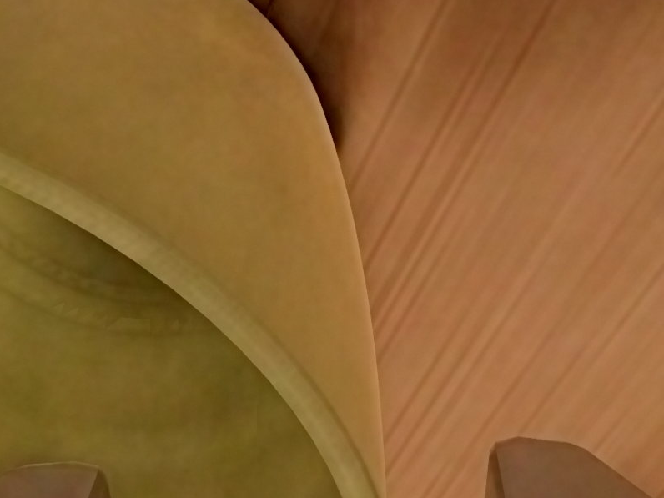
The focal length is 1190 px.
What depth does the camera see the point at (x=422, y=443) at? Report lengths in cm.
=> The depth is 16.9 cm.
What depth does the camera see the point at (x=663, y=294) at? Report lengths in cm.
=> The depth is 14.6 cm.
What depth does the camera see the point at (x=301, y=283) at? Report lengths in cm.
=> The depth is 8.6 cm.
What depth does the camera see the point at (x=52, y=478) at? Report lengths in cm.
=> The depth is 8.7 cm.
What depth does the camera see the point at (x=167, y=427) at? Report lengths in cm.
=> The depth is 14.5 cm.
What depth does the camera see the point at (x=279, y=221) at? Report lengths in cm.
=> The depth is 8.9 cm.
